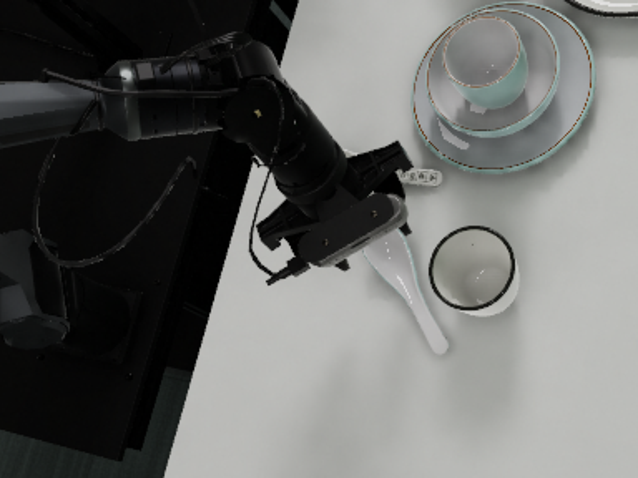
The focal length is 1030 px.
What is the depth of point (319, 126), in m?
0.809
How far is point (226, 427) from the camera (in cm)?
100.4
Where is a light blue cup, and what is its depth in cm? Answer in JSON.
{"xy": [500, 53], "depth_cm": 98.7}
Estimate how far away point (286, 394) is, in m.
0.992
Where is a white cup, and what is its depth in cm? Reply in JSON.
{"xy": [490, 274], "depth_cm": 94.6}
